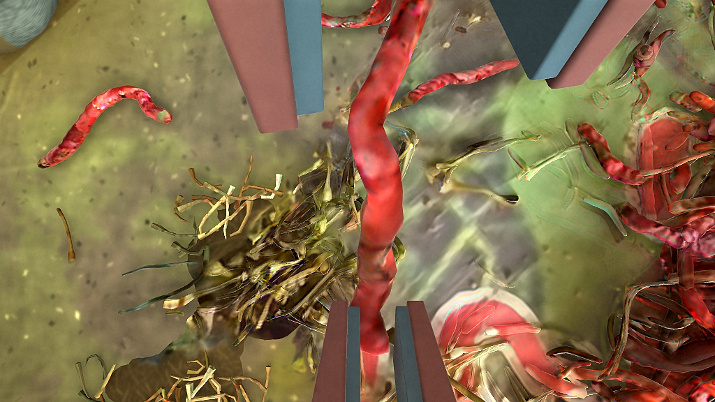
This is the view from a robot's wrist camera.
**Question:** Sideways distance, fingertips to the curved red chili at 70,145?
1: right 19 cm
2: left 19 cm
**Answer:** 2

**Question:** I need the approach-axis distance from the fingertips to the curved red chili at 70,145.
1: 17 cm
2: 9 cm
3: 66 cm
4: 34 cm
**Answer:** 1

